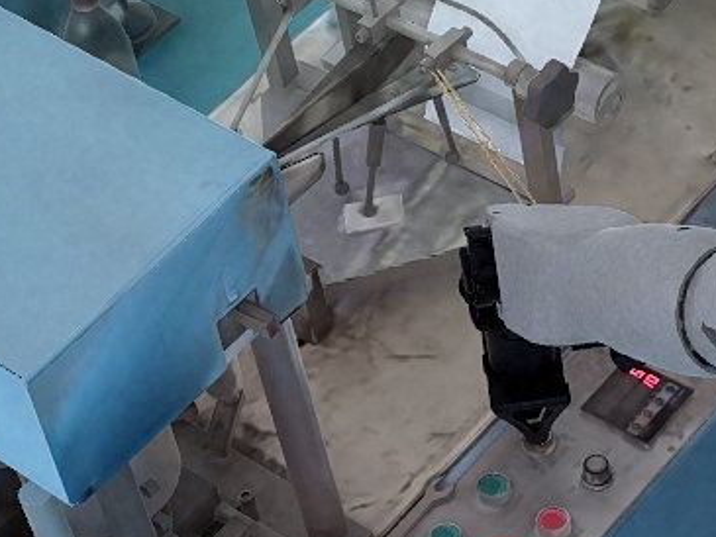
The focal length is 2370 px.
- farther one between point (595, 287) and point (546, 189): point (546, 189)
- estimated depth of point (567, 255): 1.76 m
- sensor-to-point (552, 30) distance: 2.25 m
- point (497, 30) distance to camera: 2.20 m
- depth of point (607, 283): 1.70 m
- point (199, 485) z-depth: 2.04 m
